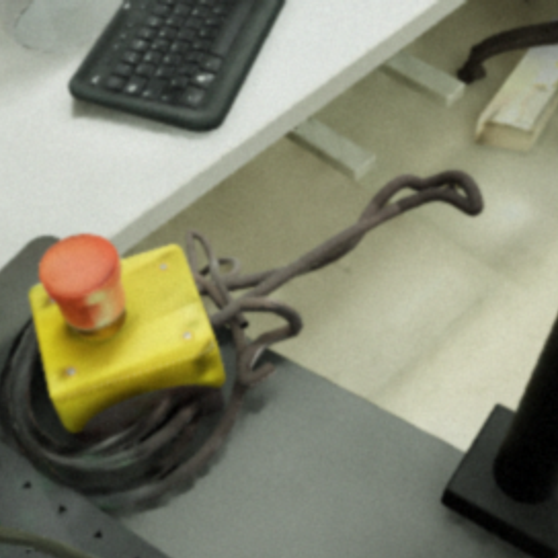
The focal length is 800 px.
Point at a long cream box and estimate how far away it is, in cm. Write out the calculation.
Pixel: (501, 124)
Edge pixels: (509, 76), (556, 106)
Size in the image = sqrt((556 - 509)**2 + (106 - 76)**2) = 56 px
Physical size ~ 11.5 cm
Distance from the camera = focal length * physical size / size in the image = 800 * 11.5 / 56 = 164.3 cm
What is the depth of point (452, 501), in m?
0.41
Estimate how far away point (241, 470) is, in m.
0.44
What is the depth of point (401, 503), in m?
0.42
